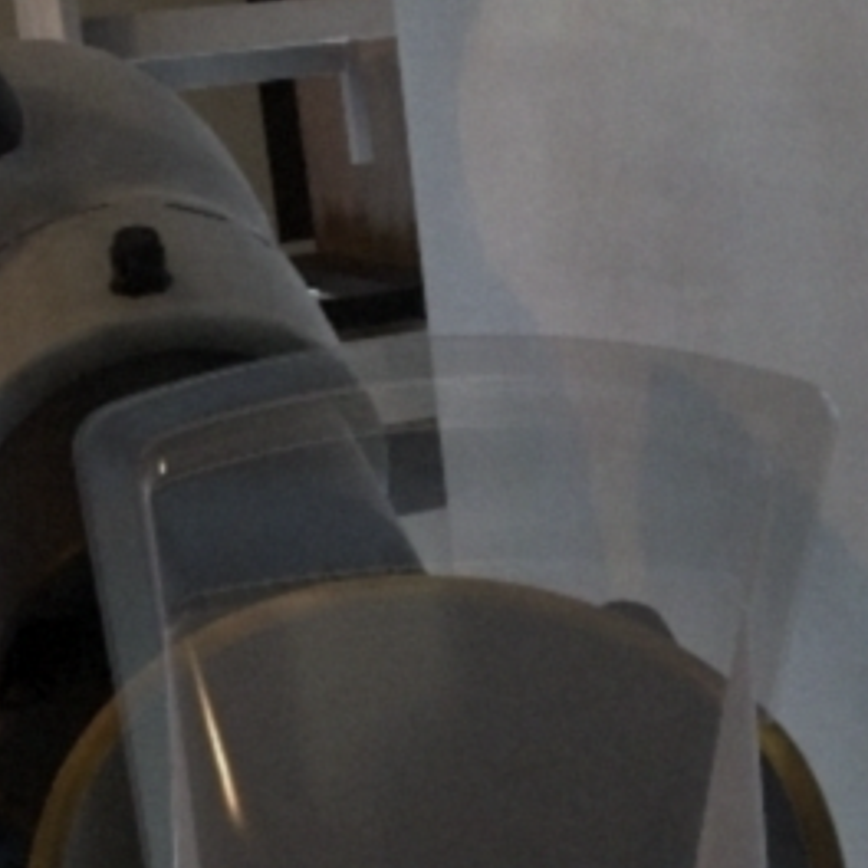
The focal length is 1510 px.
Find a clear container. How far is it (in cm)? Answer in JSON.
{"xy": [484, 682], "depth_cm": 11.6}
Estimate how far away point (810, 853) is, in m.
0.128
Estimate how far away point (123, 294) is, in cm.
27.1
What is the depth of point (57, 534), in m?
0.235
